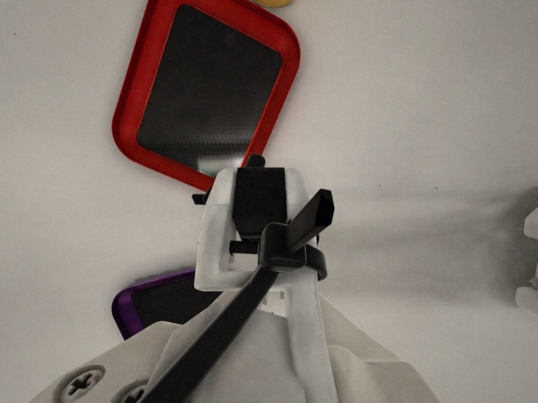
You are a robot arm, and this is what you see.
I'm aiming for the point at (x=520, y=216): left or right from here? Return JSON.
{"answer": "right"}
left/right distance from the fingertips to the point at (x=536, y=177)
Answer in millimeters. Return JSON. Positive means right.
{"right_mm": 209}
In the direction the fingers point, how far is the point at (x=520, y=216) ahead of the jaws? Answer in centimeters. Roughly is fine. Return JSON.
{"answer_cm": 4}
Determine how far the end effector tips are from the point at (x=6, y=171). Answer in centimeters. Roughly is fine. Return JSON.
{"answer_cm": 17}
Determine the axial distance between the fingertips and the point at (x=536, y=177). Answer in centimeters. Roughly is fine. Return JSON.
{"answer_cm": 4}
